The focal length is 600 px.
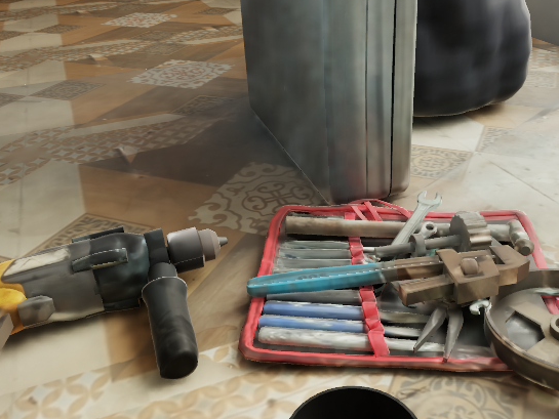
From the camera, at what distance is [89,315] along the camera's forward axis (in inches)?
24.77

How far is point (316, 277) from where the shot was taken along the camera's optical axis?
2.055 ft

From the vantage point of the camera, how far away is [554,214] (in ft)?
2.457

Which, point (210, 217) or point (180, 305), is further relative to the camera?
point (210, 217)

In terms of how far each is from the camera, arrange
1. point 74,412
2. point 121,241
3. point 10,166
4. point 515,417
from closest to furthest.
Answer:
point 515,417 < point 74,412 < point 121,241 < point 10,166

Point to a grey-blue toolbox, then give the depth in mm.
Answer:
(306, 88), 775 mm

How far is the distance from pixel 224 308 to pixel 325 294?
0.351ft

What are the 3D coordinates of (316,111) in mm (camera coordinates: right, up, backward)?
(48, 126, -751)

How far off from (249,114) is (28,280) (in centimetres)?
60.9

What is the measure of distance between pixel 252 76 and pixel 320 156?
0.336 meters

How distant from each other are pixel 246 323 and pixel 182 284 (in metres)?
0.077

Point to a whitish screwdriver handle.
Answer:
(350,342)

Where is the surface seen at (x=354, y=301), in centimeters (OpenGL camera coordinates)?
(7.6, -9.2, -61.0)

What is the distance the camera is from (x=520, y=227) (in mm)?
676

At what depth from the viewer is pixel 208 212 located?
31.98 inches

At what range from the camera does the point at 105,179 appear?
918 millimetres

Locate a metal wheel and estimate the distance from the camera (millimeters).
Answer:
[538, 286], 610 millimeters

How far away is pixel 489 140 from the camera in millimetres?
955

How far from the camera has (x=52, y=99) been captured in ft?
4.130

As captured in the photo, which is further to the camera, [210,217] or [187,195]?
[187,195]
